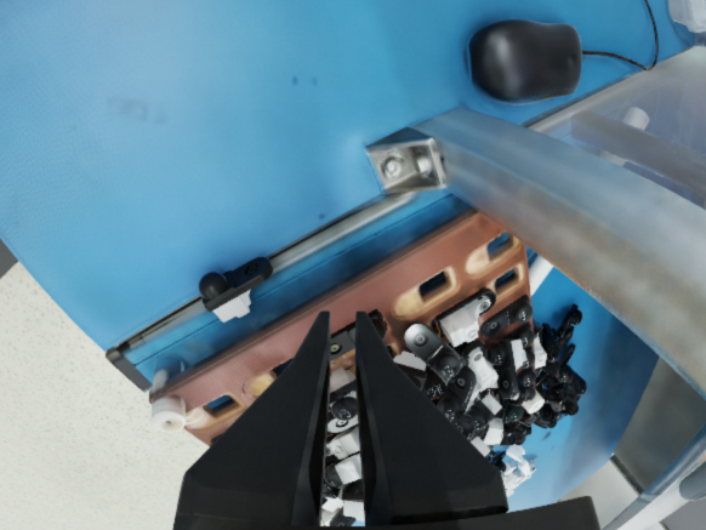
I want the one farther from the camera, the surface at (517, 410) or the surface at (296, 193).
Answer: the surface at (517, 410)
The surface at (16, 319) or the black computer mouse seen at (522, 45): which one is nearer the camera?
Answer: the black computer mouse seen at (522, 45)
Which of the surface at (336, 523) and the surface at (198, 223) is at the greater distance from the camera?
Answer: the surface at (336, 523)
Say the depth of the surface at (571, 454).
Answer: about 0.848 meters
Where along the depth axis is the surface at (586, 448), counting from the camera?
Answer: about 0.886 meters
